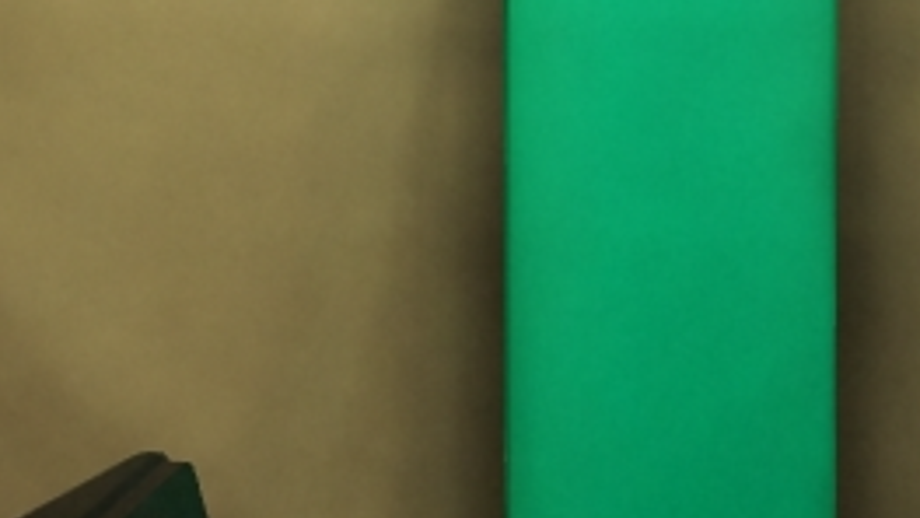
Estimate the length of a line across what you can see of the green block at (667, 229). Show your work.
True size ≈ 2.8 cm
Opposite edges: (503, 229), (835, 229)
Apparent size = 835 − 503 = 332 px
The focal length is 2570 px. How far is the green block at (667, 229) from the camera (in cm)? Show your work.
Depth = focal length × true size ÷ apparent size = 2570 × 2.8 ÷ 332 = 21.7 cm
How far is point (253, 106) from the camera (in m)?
0.231
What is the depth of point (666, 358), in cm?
22.0
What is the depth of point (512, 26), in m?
0.217
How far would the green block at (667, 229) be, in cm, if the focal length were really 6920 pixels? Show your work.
Depth = focal length × true size ÷ apparent size = 6920 × 2.8 ÷ 332 = 58.4 cm
